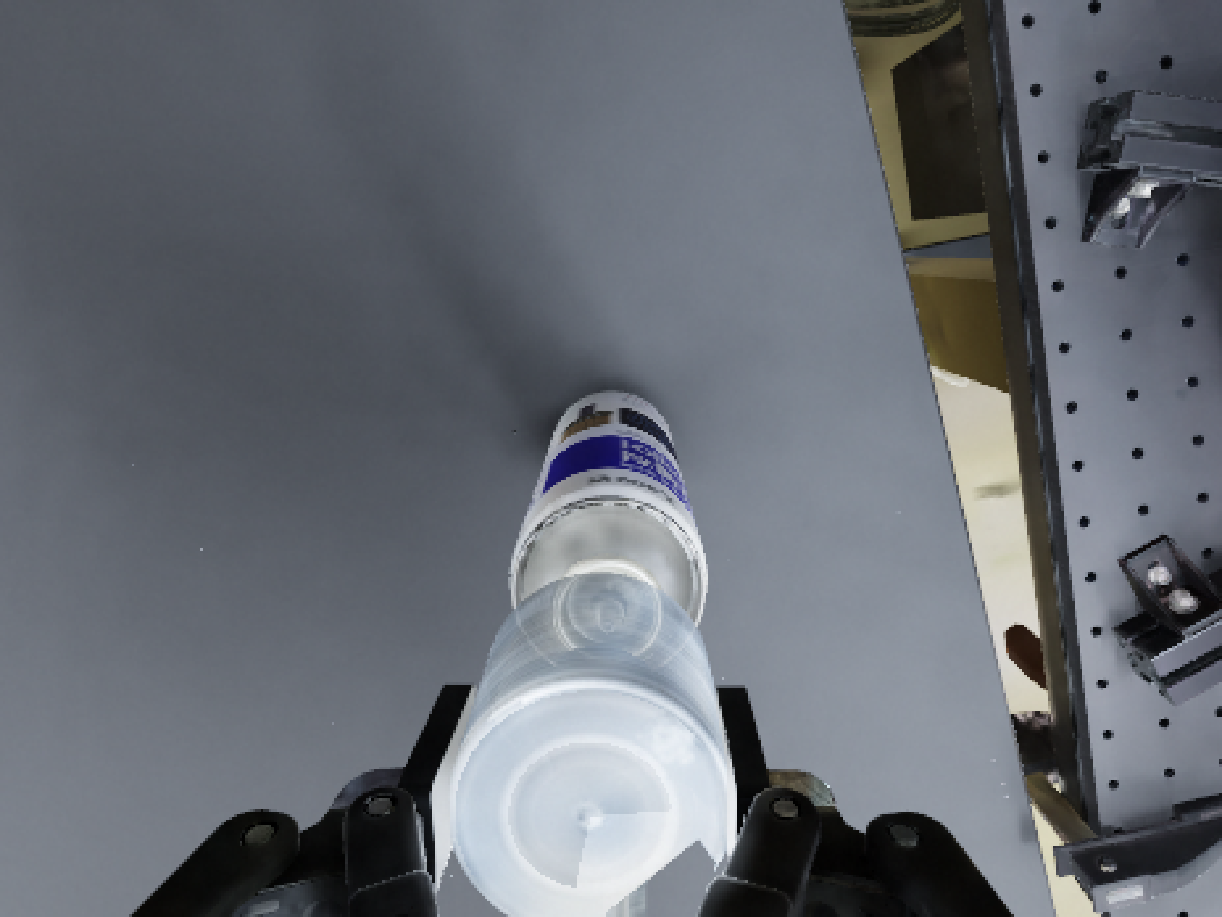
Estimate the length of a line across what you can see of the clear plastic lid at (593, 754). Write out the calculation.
True size: about 5.2 cm
Edges: (458, 754), (723, 754)
Size in pixels = 723 - 458 = 265 px
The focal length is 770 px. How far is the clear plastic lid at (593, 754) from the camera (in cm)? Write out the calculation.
Depth = focal length * true size / size in pixels = 770 * 5.2 / 265 = 15.1 cm
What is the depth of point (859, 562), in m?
0.404
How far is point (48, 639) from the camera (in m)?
0.401
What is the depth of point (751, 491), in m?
0.397
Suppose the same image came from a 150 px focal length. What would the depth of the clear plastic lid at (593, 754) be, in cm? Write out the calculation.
Depth = focal length * true size / size in pixels = 150 * 5.2 / 265 = 2.9 cm
